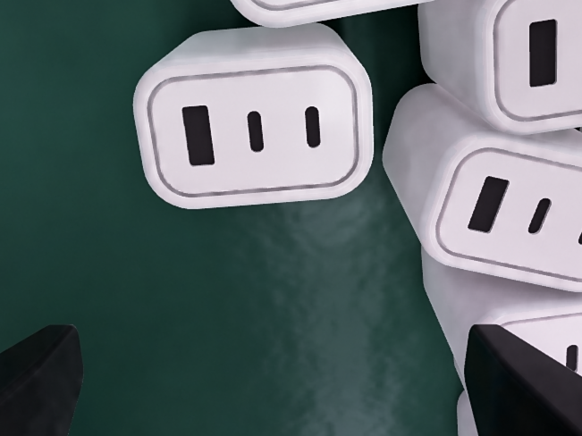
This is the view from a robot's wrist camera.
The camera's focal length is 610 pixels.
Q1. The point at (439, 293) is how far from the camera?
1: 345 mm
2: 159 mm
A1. 2: 159 mm

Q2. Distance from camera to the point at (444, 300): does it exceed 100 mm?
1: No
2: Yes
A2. 2: Yes

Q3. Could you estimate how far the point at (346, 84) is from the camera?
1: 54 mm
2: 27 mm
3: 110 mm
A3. 3: 110 mm

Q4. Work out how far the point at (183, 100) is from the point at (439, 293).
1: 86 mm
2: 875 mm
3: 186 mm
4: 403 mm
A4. 1: 86 mm

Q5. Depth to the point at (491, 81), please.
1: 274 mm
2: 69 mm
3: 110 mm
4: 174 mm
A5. 3: 110 mm

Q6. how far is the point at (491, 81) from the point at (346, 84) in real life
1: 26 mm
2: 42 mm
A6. 1: 26 mm

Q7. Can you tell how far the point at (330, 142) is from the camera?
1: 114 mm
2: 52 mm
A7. 1: 114 mm

